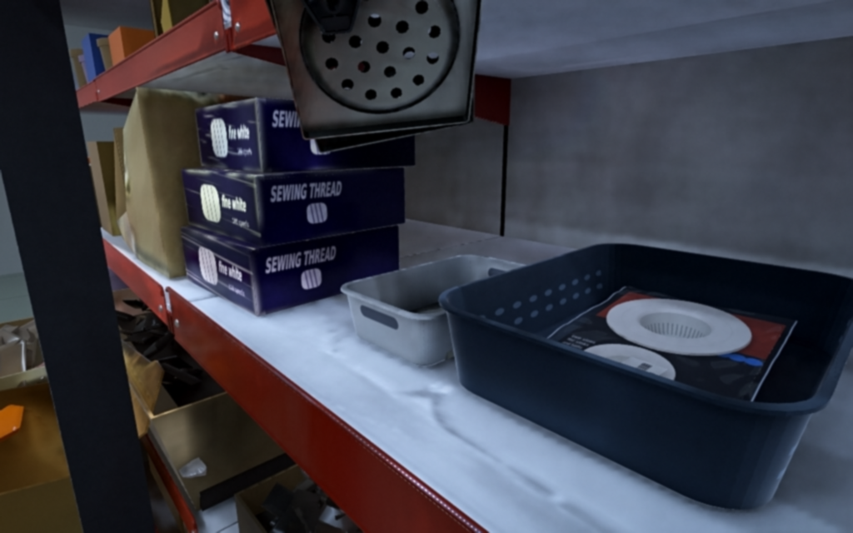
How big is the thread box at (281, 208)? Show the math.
Physical size: about 28.6 cm
Opposite edges: (186, 209), (404, 208)
Size in the image = sqrt((404 - 186)^2 + (209 - 208)^2) = 218 px
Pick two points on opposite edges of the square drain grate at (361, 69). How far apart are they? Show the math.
Physical size: about 10.0 cm
Opposite edges: (286, 69), (474, 69)
Size in the image = 474 - 286 = 188 px
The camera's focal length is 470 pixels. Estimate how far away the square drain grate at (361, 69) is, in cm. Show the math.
Distance from the camera = focal length * physical size / size in the image = 470 * 10.0 / 188 = 25.0 cm
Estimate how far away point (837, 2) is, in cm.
40.1
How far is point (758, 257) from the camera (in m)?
0.632
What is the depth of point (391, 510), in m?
0.247
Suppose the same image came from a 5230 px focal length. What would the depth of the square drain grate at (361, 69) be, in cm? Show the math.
Distance from the camera = focal length * physical size / size in the image = 5230 * 10.0 / 188 = 278.2 cm
